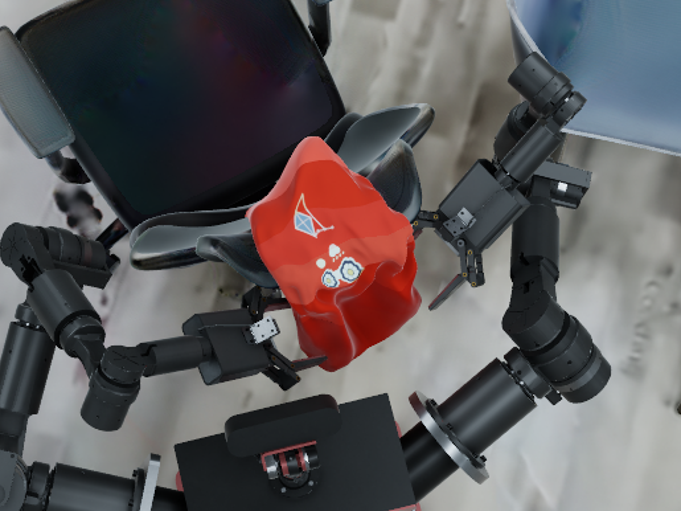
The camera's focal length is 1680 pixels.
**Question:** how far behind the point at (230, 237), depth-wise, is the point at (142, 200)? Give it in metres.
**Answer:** 0.65

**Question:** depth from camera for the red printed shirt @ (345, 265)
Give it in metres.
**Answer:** 2.37

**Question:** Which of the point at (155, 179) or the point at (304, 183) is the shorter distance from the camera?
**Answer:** point at (304, 183)

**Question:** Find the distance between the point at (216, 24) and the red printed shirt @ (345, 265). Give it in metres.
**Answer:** 0.96

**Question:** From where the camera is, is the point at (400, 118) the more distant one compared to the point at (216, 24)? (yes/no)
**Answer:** No.

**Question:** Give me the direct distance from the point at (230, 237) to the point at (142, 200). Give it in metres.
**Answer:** 0.69

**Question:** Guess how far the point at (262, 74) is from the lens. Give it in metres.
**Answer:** 3.16

